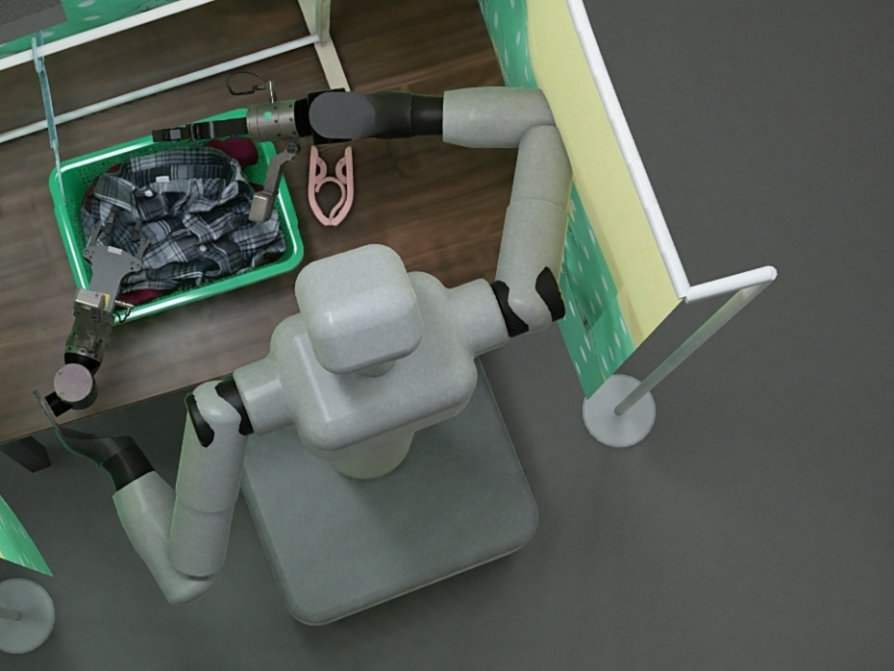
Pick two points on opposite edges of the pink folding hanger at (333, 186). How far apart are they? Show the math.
Actual size ≈ 7.2 cm
Opposite edges: (308, 186), (353, 186)
Apparent size = 353 - 308 = 45 px
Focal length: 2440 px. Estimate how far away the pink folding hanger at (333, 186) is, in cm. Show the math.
Depth = focal length × actual size / apparent size = 2440 × 7.2 / 45 = 390.4 cm
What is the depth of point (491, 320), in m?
3.391
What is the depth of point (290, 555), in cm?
430.9
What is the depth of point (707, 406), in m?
4.643
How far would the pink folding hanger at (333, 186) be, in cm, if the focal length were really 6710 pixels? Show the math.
Depth = focal length × actual size / apparent size = 6710 × 7.2 / 45 = 1073.6 cm
